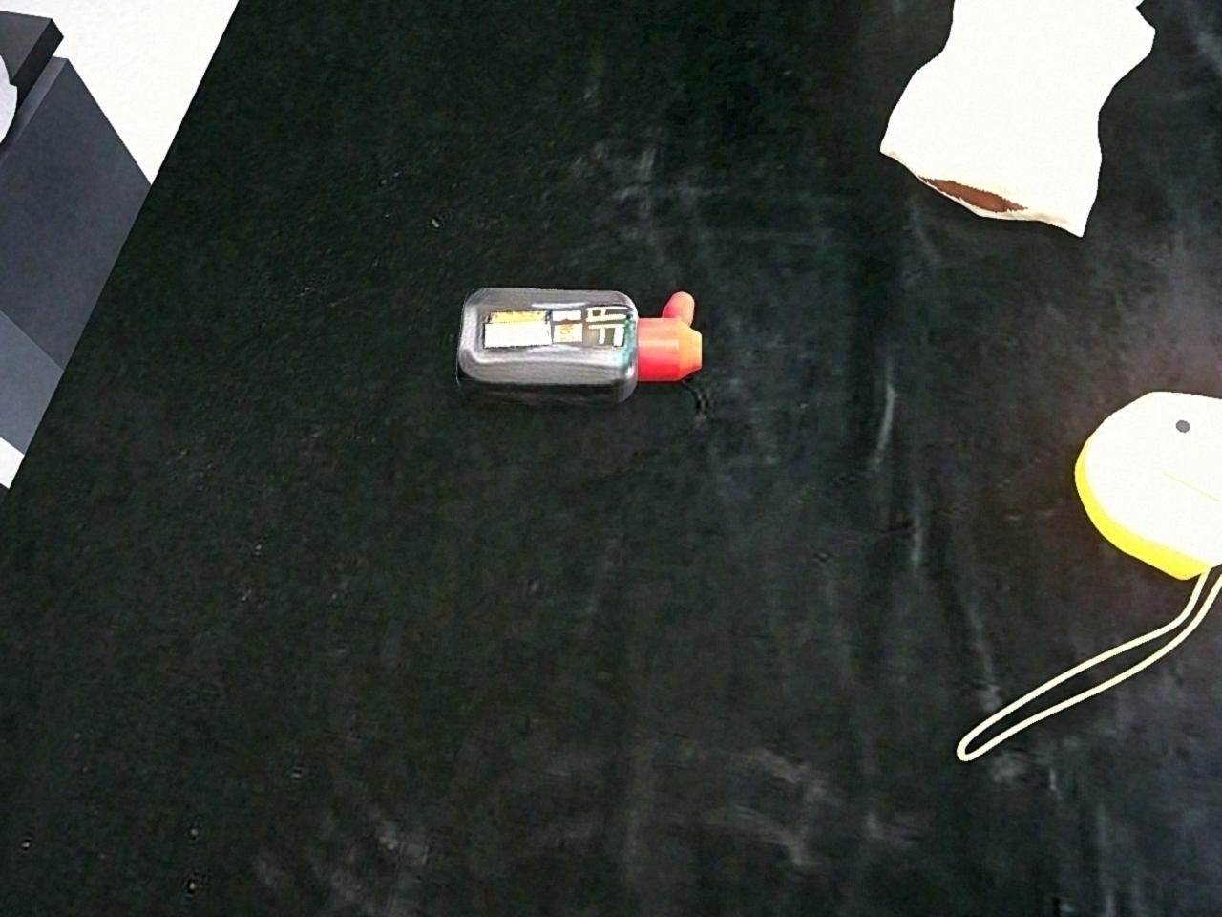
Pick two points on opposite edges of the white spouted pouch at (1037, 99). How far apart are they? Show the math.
Physical size: about 8.9 cm
Endpoints: (930, 60), (1097, 122)
Size in the image = sqrt((1097 - 930)^2 + (122 - 60)^2) = 178 px
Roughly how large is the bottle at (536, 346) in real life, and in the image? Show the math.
Physical size: about 7.8 cm
Endpoints: (458, 345), (637, 348)
Size in the image = sqrt((637 - 458)^2 + (348 - 345)^2) = 179 px
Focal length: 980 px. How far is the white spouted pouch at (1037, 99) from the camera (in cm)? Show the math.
Depth = focal length * physical size / size in the image = 980 * 8.9 / 178 = 49.0 cm
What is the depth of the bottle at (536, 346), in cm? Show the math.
Depth = focal length * physical size / size in the image = 980 * 7.8 / 179 = 42.7 cm
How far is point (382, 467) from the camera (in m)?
0.438
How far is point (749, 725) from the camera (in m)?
0.386
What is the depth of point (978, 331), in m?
0.460
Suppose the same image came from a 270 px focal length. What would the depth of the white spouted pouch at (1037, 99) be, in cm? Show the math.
Depth = focal length * physical size / size in the image = 270 * 8.9 / 178 = 13.5 cm
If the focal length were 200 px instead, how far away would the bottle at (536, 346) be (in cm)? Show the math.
Depth = focal length * physical size / size in the image = 200 * 7.8 / 179 = 8.7 cm
